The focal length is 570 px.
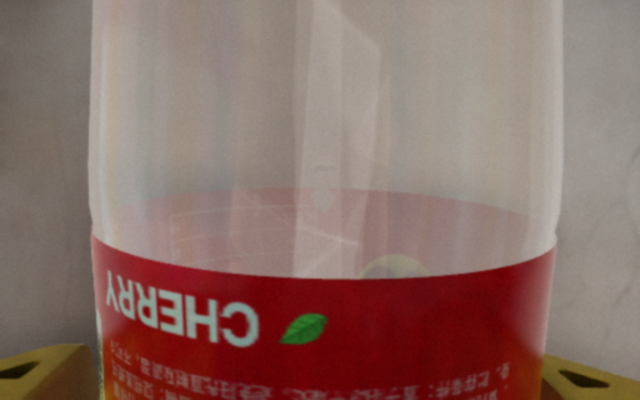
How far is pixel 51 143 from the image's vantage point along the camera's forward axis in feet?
0.372

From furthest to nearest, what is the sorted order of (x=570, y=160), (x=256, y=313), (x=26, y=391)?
(x=570, y=160) → (x=26, y=391) → (x=256, y=313)

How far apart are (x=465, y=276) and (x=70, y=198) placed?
8.8 centimetres

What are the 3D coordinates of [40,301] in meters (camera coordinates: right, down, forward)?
(-0.058, 0.021, 0.118)

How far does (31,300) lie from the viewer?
0.387 feet

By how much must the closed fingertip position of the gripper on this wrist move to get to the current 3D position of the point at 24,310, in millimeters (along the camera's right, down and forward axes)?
(-58, -6, 20)

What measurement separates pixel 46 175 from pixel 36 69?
0.068ft

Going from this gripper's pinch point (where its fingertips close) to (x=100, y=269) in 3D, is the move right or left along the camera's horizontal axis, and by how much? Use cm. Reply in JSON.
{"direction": "left", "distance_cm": 2.2}

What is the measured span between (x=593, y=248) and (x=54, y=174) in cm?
10.9

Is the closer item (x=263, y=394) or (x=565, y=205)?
(x=263, y=394)

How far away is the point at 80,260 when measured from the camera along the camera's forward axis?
0.117m

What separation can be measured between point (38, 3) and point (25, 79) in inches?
0.58

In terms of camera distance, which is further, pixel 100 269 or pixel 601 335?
pixel 601 335

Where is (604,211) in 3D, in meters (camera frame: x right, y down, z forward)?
(0.057, 0.002, 0.114)

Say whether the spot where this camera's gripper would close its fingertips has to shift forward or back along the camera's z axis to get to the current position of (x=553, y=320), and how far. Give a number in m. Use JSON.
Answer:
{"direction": "forward", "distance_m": 0.019}

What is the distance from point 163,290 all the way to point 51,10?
0.258ft

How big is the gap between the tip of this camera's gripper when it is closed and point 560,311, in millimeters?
56

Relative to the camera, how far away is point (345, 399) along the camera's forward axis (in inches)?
2.13

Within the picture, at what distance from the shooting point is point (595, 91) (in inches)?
4.36

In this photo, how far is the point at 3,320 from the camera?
0.389 ft

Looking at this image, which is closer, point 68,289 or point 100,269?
point 100,269

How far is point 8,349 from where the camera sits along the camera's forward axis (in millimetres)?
119

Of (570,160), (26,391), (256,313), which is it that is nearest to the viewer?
(256,313)

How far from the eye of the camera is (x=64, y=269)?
0.117 metres

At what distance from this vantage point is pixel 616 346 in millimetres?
118

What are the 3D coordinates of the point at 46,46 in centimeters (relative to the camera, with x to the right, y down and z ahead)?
(-5.3, -3.0, 11.1)
